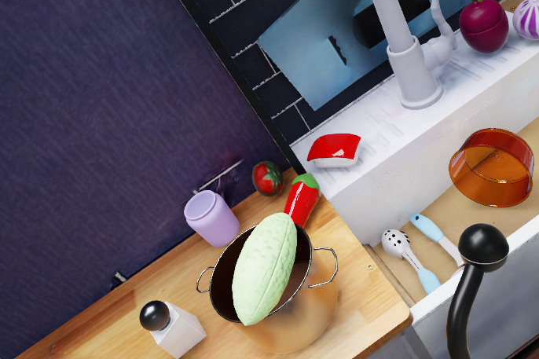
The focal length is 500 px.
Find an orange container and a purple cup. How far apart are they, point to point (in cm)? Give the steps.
Orange container: at (496, 159), depth ≈ 55.3 cm
Purple cup: at (218, 219), depth ≈ 54.8 cm
Offset across the image ≈ 31.1 cm
Depth offset = 55.3 − 54.8 = 0.5 cm
Straight-line distance = √(offset across the image² + depth offset²) = √(31.1² + 0.5²) = 31.1 cm
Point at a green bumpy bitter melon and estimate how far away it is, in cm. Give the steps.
Pixel: (264, 277)
Opposite edges: (244, 325), (282, 212)
Apparent size = √((282 − 244)² + (325 − 212)²) = 119 px
Physical size ≈ 9.7 cm
Depth = focal length × physical size ÷ apparent size = 500 × 9.7 ÷ 119 = 40.8 cm
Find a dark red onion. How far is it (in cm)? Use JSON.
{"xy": [488, 30], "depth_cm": 56.9}
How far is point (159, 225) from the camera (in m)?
0.582
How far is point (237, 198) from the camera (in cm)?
60.7
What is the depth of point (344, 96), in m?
0.648
